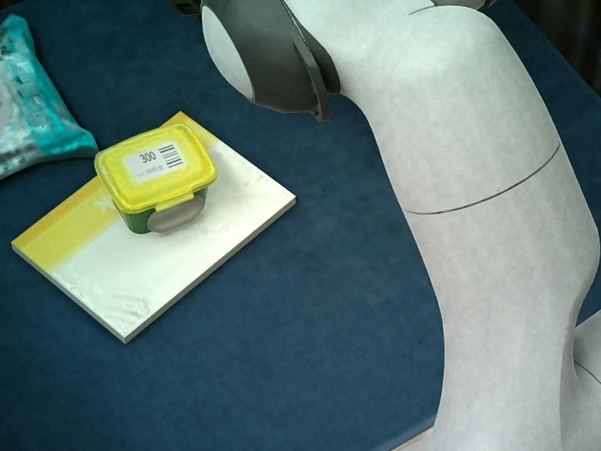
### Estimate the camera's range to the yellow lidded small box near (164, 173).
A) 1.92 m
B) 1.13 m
A)

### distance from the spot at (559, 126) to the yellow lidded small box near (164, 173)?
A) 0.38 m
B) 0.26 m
A)

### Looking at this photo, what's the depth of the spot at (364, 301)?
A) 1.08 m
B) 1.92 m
B)

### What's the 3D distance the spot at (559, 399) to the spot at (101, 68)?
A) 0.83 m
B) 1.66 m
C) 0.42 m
A)

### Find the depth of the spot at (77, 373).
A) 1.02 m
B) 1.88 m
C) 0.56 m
B)

